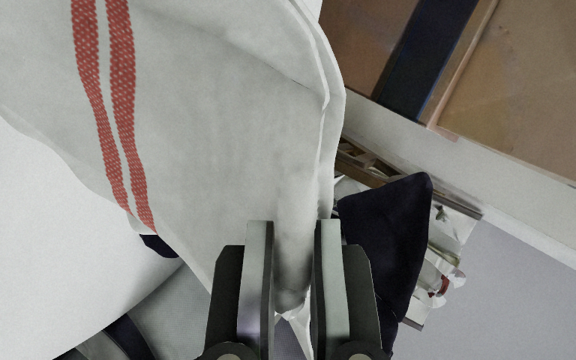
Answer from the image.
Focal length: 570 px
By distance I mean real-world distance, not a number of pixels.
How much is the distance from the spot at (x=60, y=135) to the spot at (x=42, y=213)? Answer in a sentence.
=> In the real scene, the spot at (x=60, y=135) and the spot at (x=42, y=213) are separated by 493 mm, point to point.
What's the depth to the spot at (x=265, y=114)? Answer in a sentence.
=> Looking through the camera, the spot at (x=265, y=114) is about 143 mm away.
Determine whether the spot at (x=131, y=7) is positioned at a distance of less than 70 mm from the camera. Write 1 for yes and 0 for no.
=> 0
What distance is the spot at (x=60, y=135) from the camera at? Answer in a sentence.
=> Measured from the camera, the spot at (x=60, y=135) is 224 mm away.
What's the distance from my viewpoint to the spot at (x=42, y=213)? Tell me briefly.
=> The spot at (x=42, y=213) sits 671 mm from the camera.
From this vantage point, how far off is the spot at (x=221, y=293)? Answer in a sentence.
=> Relative to the camera, the spot at (x=221, y=293) sits at a depth of 128 mm.
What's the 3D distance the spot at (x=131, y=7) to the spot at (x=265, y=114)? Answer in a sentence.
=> The distance of the spot at (x=131, y=7) from the spot at (x=265, y=114) is about 53 mm.
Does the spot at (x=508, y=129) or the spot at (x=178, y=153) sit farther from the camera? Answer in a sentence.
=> Of the spot at (x=508, y=129) and the spot at (x=178, y=153), the one with the larger depth is the spot at (x=508, y=129).
